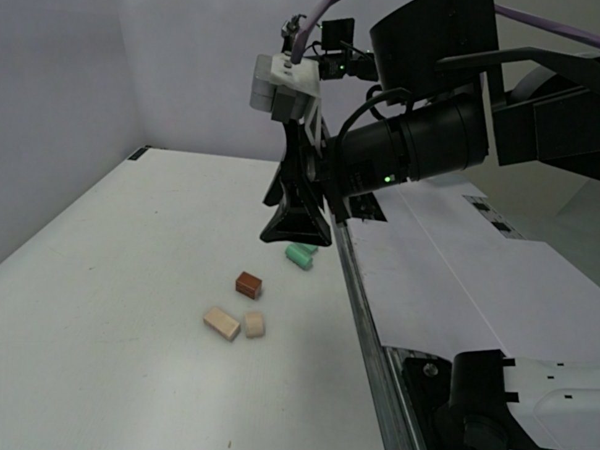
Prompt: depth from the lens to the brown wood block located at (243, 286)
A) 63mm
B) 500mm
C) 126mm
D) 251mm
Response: B)

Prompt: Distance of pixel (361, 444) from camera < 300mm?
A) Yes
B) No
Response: B)

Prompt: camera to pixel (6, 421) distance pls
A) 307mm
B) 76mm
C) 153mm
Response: A)

